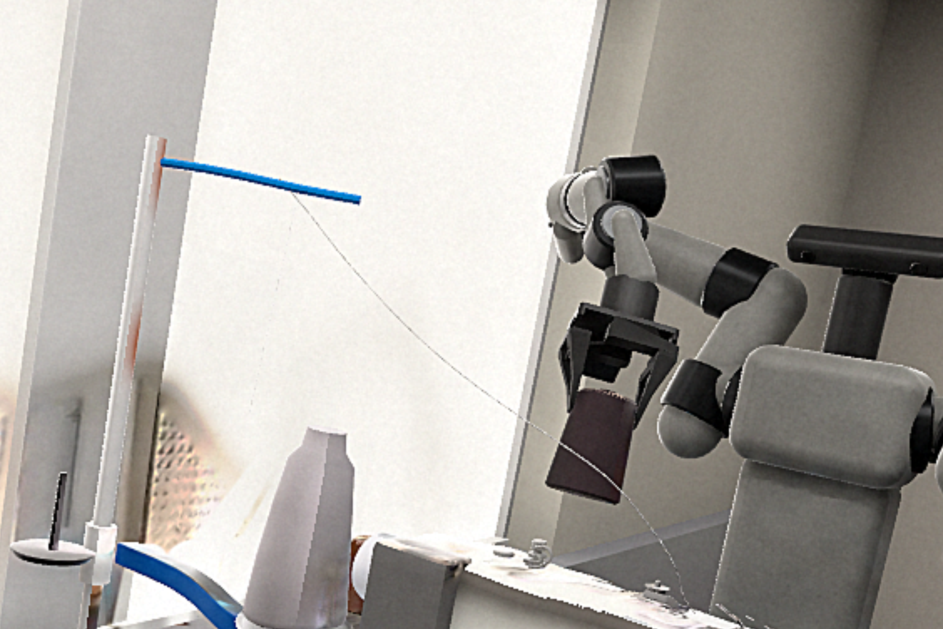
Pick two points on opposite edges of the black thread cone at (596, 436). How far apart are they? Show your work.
Actual size ≈ 10.6 cm
Opposite edges: (581, 496), (608, 389)
Size in pixels = sqrt((608 - 581)^2 + (496 - 389)^2) = 110 px
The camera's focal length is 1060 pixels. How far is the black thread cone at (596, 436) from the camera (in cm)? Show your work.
Distance = focal length * actual size / size in pixels = 1060 * 10.6 / 110 = 102.1 cm
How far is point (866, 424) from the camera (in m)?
1.128
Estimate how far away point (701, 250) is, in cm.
131.4
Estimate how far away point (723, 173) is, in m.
2.392
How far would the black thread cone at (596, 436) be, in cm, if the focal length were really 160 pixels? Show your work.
Distance = focal length * actual size / size in pixels = 160 * 10.6 / 110 = 15.4 cm
